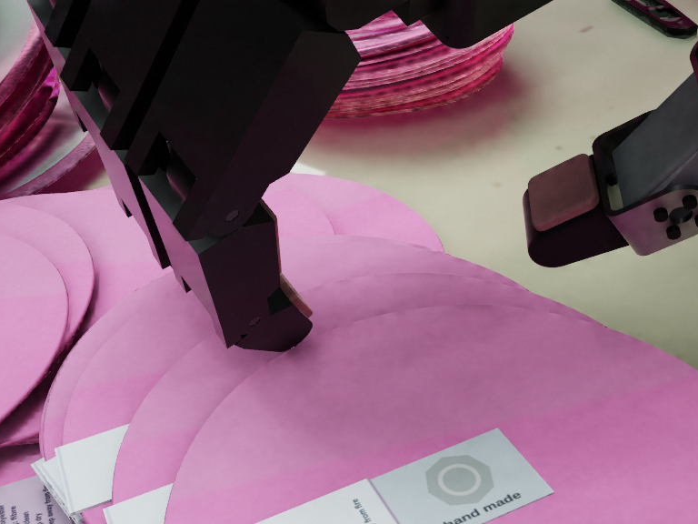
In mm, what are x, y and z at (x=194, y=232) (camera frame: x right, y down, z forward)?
(-35, -7, 224)

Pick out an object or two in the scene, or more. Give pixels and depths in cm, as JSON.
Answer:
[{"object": "thin black slotted bar", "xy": [686, 30], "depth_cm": 58.0}]

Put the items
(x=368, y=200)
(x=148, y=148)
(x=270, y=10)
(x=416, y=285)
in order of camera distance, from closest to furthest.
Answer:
(x=270, y=10), (x=148, y=148), (x=416, y=285), (x=368, y=200)

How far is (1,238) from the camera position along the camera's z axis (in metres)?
0.40

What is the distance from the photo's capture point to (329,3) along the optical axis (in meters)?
0.19

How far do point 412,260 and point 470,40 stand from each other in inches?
5.79

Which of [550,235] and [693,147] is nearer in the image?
[693,147]

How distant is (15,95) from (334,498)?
28.2cm

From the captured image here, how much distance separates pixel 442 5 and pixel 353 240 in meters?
0.17

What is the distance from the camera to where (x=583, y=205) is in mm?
283

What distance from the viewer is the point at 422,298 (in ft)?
1.10

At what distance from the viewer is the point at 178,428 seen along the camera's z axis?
0.957 feet

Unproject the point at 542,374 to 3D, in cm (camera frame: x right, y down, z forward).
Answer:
(5.7, 3.3, 29.4)

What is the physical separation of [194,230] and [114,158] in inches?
1.92

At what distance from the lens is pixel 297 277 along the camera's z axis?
35.7 cm

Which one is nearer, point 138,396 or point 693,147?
point 693,147

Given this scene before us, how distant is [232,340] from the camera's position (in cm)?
27.9

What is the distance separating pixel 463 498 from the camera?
25.6cm
